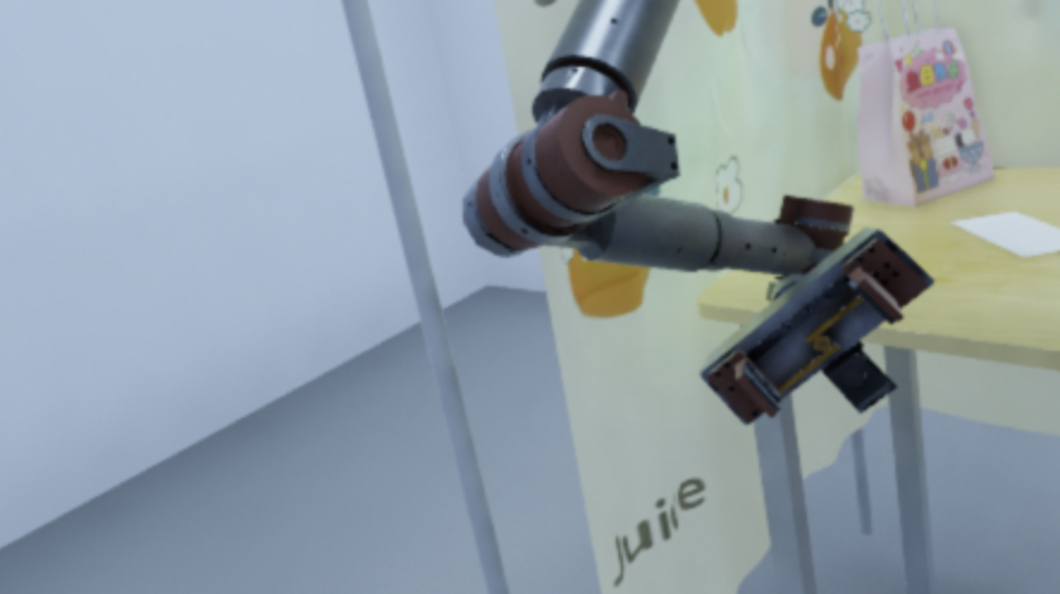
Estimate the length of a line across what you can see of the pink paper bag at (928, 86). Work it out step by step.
Actual span ≈ 15.0 cm
Edge pixels: (859, 104), (968, 76)
Apparent span = sqrt((968 - 859)^2 + (104 - 76)^2) = 113 px
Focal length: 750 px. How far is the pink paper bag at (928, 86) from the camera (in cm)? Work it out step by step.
Depth = focal length * actual span / apparent span = 750 * 15.0 / 113 = 99.6 cm
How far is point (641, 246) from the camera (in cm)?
57.1
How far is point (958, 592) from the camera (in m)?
1.269
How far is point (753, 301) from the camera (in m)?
0.803
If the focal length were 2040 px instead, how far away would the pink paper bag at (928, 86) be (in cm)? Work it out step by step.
Depth = focal length * actual span / apparent span = 2040 * 15.0 / 113 = 270.8 cm
